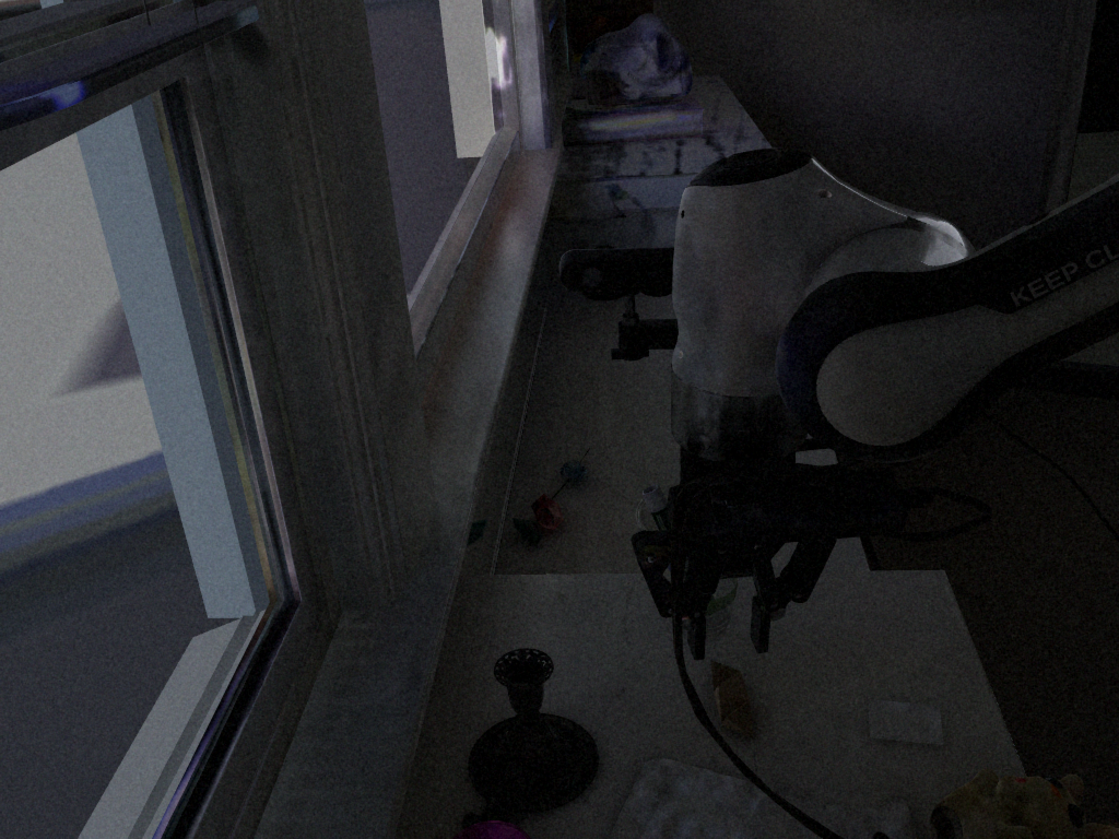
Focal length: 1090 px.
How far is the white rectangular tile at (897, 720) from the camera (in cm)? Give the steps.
True size: about 5.1 cm
Edge pixels: (868, 718), (941, 725)
Size in the image = sqrt((941 - 868)^2 + (725 - 718)^2) = 73 px
Depth = focal length * true size / size in the image = 1090 * 5.1 / 73 = 76.2 cm
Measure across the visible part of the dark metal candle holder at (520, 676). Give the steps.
True size: about 8.1 cm
Edge pixels: (498, 722), (598, 750)
Size in the image = sqrt((598 - 498)^2 + (750 - 722)^2) = 104 px
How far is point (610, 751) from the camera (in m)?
0.793
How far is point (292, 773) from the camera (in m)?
0.698
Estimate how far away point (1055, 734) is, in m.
2.177
